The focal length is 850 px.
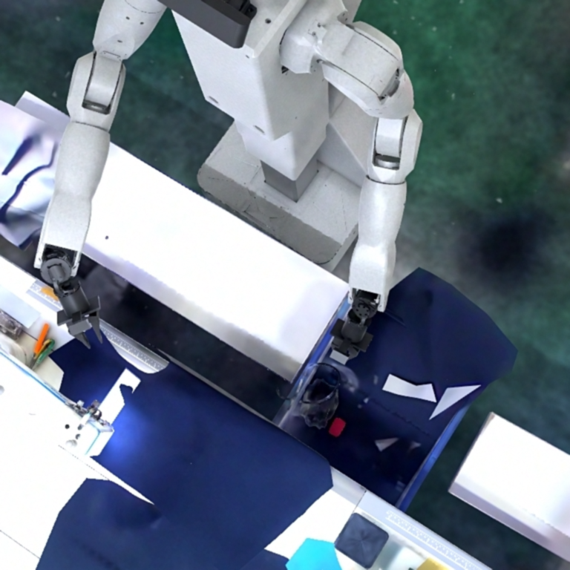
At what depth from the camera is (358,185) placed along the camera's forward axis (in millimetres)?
2576

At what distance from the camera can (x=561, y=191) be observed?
110.35 inches

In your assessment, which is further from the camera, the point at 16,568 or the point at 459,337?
the point at 459,337

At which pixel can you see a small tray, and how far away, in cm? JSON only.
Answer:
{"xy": [363, 541], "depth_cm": 197.0}

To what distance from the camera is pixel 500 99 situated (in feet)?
9.418

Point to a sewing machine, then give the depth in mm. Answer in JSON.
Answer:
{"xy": [30, 393], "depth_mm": 1848}

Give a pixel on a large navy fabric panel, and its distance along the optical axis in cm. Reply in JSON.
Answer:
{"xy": [198, 463], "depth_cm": 202.0}

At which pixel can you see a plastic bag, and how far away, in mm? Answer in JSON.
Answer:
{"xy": [315, 402], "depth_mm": 2291}

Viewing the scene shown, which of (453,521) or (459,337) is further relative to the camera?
(453,521)

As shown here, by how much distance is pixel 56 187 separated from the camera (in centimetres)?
187.7

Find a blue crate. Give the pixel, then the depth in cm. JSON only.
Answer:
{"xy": [426, 463], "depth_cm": 224.9}

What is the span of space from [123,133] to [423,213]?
106.0 centimetres

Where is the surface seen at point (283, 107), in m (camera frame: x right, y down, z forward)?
(-0.002, -0.361, 1.734)

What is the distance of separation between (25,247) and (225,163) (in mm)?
649

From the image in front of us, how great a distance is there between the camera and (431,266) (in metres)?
2.783

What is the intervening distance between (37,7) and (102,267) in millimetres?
987

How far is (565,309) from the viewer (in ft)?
8.971

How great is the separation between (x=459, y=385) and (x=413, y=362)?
0.138 meters

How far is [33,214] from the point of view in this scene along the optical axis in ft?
7.907

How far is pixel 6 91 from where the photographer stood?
297.7 cm

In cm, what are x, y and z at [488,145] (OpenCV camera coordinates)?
(68.2, -46.9, 284.5)

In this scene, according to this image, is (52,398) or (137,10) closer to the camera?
(137,10)
